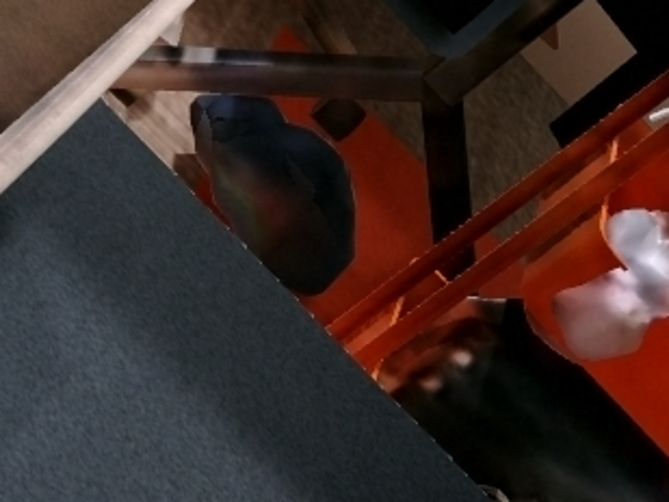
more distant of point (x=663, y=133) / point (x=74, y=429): point (x=663, y=133)
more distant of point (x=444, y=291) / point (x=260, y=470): point (x=444, y=291)
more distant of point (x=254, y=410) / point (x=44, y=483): point (x=254, y=410)
